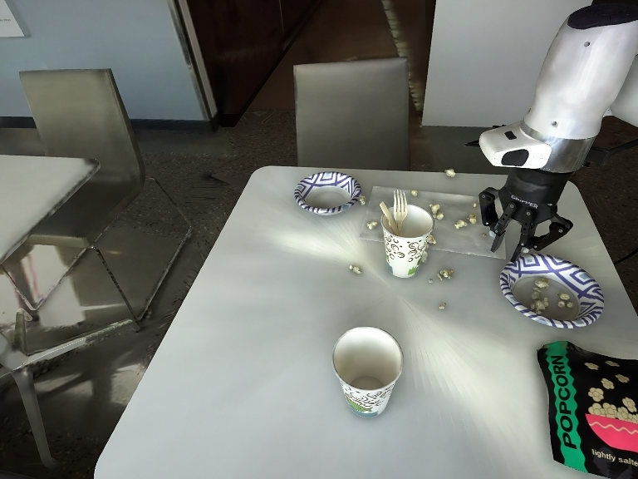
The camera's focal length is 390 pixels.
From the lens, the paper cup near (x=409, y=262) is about 0.67 m away.
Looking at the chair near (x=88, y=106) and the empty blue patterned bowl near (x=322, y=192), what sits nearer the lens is the empty blue patterned bowl.
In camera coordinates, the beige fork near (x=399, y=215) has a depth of 0.68 m.
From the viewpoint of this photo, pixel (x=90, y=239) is 1.32 m away.
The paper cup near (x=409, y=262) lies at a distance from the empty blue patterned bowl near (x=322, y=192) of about 0.32 m.
